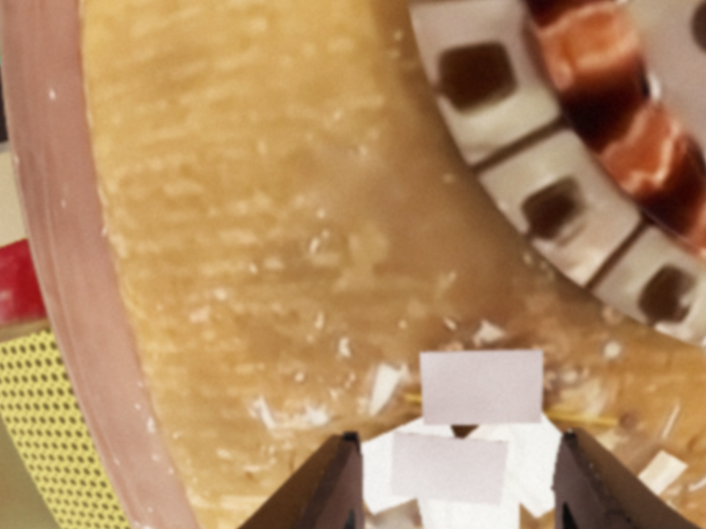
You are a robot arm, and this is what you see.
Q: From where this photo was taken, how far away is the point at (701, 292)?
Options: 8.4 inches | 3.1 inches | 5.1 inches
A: 3.1 inches
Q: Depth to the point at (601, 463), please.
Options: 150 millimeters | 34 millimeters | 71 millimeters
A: 71 millimeters
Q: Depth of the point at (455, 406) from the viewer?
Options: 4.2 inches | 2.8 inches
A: 4.2 inches
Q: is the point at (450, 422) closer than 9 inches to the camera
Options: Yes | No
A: Yes
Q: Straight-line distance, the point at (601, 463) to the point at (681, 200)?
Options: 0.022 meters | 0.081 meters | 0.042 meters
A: 0.042 meters
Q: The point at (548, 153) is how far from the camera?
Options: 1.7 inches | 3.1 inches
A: 3.1 inches
